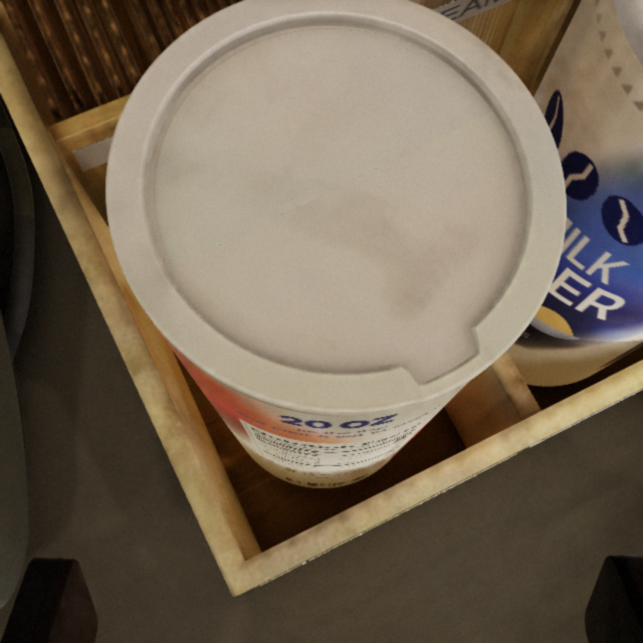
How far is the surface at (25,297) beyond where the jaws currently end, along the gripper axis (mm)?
about 160 mm

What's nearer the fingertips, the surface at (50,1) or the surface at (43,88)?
the surface at (43,88)

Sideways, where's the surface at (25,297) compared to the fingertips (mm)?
126 mm to the left

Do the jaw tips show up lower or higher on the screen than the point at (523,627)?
higher

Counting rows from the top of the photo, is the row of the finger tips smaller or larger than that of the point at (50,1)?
larger

